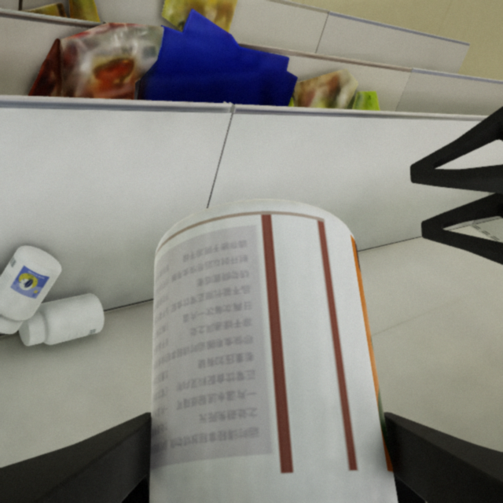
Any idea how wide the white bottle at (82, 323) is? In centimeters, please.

4.9 cm

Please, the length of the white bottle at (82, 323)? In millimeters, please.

69 mm

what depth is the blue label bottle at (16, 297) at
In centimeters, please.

55.8 cm

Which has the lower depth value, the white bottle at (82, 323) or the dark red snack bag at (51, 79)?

the white bottle

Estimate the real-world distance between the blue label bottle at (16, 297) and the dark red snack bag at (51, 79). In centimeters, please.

41.7 cm

